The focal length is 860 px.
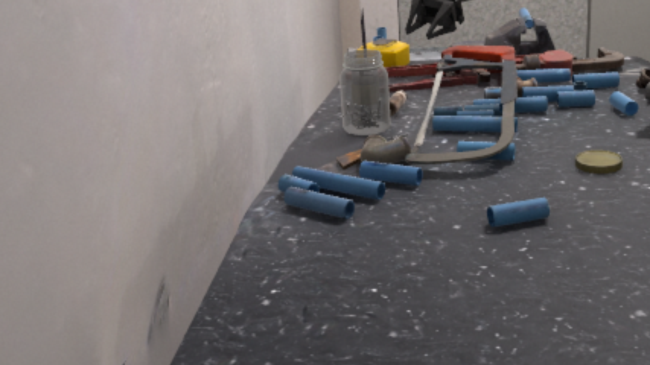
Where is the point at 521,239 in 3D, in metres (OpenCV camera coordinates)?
(0.193, 0.056, 0.840)

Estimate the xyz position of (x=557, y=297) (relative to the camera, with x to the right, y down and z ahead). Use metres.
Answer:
(0.200, 0.099, 0.734)

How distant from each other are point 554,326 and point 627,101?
553 millimetres

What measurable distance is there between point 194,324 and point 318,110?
598 millimetres

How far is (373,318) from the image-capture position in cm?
72.6

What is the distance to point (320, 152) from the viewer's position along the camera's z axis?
43.73 inches

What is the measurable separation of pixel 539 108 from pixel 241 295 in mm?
591

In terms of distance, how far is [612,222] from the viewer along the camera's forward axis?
858 millimetres

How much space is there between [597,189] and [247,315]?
0.43 m

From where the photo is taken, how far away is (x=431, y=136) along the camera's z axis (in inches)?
44.80

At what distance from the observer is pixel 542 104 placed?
1.18 meters

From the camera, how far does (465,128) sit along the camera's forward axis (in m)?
1.14

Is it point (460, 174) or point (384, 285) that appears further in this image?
point (460, 174)

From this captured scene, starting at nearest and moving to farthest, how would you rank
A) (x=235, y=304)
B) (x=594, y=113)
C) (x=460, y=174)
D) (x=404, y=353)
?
(x=404, y=353) < (x=235, y=304) < (x=460, y=174) < (x=594, y=113)

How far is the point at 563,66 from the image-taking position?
1.33m

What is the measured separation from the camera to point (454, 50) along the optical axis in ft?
4.67

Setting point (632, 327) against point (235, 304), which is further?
point (235, 304)
